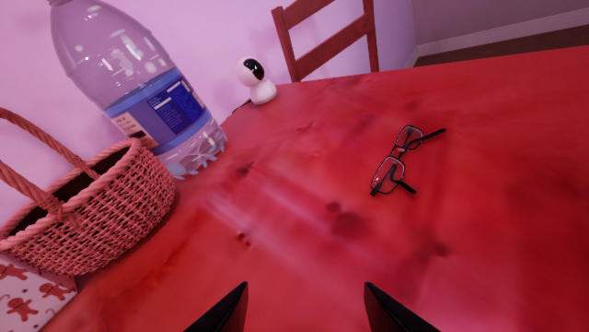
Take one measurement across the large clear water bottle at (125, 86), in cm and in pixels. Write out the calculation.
Real size: about 15.7 cm
Edges: (101, 111), (164, 48)
Apparent size = sqrt((164 - 101)^2 + (111 - 48)^2) = 89 px
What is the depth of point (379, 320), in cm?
8.3
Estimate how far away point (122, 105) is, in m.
0.40
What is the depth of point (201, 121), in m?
0.48
